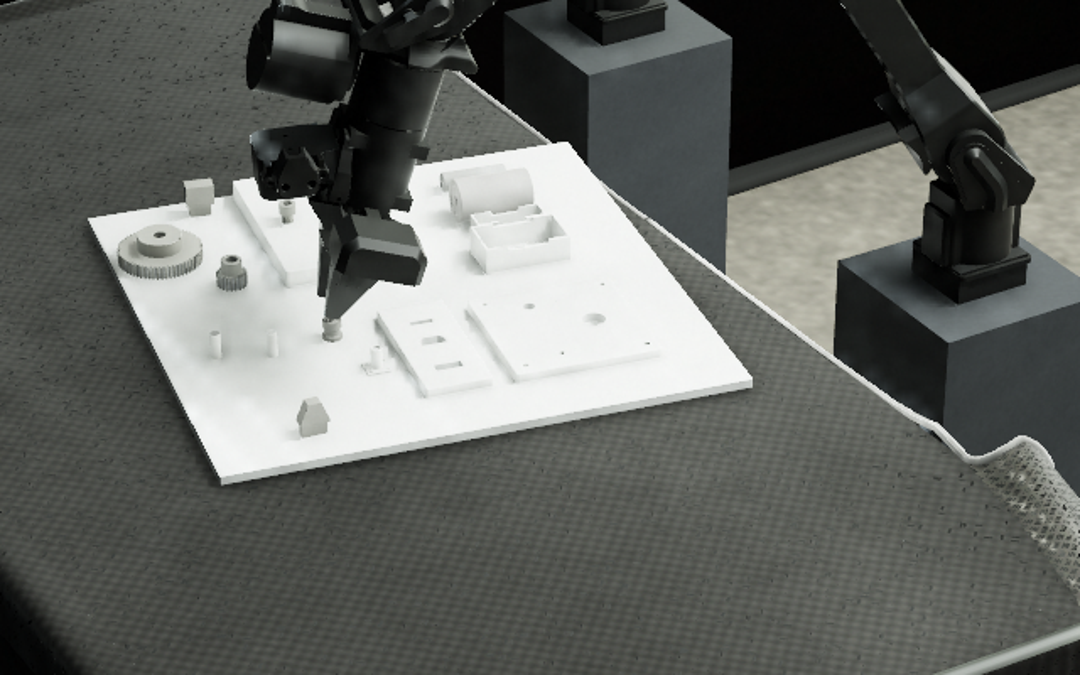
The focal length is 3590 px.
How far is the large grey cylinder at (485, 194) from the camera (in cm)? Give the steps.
Real span ≈ 6.5 cm
Edges: (449, 202), (532, 185)
Span in pixels = √((532 - 449)² + (202 - 185)²) = 85 px
Depth = focal length × real span / span in pixels = 3590 × 6.5 / 85 = 274.5 cm
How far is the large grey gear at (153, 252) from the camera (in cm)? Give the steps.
Real span ≈ 6.3 cm
Edges: (116, 252), (202, 252)
Span in pixels = 202 - 116 = 86 px
Depth = focal length × real span / span in pixels = 3590 × 6.3 / 86 = 263.0 cm
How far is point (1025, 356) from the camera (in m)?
2.609
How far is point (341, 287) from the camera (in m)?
2.499
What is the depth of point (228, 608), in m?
2.271
